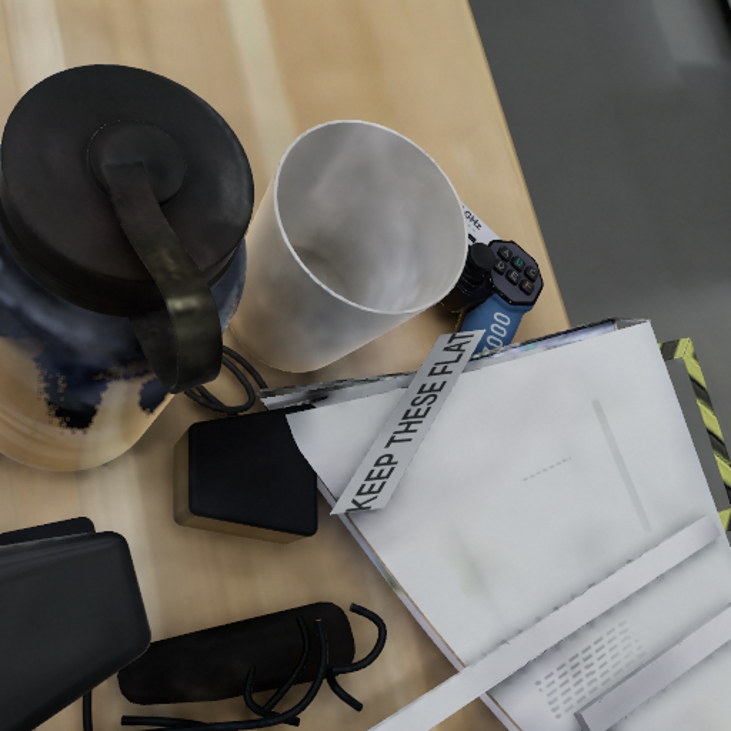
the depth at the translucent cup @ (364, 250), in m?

0.448 m

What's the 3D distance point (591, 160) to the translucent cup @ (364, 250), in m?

1.890 m

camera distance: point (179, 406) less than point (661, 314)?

yes

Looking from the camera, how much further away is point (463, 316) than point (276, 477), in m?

0.104 m

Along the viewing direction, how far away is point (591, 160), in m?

2.164 m

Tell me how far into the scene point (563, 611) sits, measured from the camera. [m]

0.396 m

